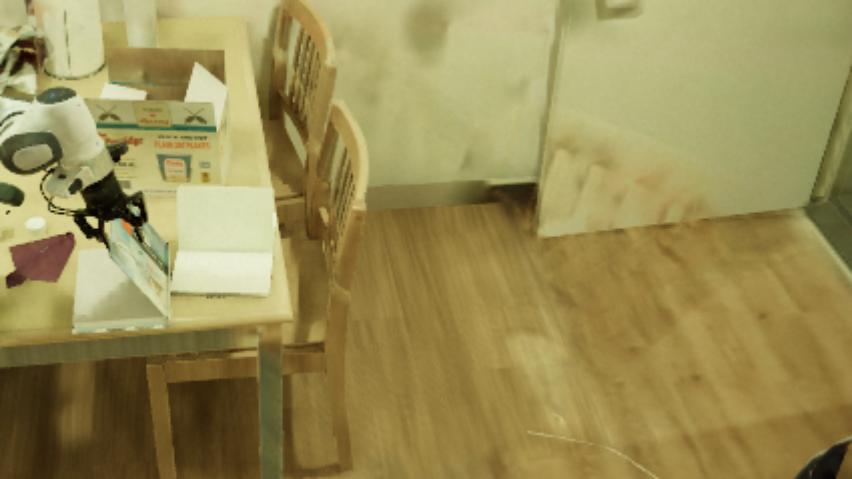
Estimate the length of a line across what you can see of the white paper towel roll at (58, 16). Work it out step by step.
Actual span ≈ 16.6 cm
Opposite edges: (36, 20), (99, 11)
Apparent span = sqrt((99 - 36)^2 + (20 - 11)^2) = 64 px
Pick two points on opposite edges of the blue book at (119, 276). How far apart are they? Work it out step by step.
Actual span ≈ 19.7 cm
Opposite edges: (76, 276), (169, 276)
Apparent span = 169 - 76 = 93 px
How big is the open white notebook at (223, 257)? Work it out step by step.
Actual span ≈ 24.9 cm
Opposite edges: (223, 186), (223, 298)
Apparent span = 298 - 186 = 112 px
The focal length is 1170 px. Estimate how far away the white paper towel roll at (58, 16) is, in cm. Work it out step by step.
Distance from the camera = focal length * actual span / apparent span = 1170 * 16.6 / 64 = 303.5 cm
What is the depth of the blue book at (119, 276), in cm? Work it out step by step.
Distance from the camera = focal length * actual span / apparent span = 1170 * 19.7 / 93 = 247.8 cm
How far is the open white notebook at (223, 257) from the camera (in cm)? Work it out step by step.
Distance from the camera = focal length * actual span / apparent span = 1170 * 24.9 / 112 = 260.1 cm
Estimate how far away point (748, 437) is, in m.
3.191
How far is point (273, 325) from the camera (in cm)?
244.3
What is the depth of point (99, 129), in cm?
262.9
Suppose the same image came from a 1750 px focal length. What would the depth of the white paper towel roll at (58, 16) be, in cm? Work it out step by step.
Distance from the camera = focal length * actual span / apparent span = 1750 * 16.6 / 64 = 453.9 cm
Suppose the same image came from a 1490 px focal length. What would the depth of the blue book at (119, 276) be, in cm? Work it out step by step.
Distance from the camera = focal length * actual span / apparent span = 1490 * 19.7 / 93 = 315.6 cm
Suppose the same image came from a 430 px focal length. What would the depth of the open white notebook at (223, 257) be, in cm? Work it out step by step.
Distance from the camera = focal length * actual span / apparent span = 430 * 24.9 / 112 = 95.6 cm
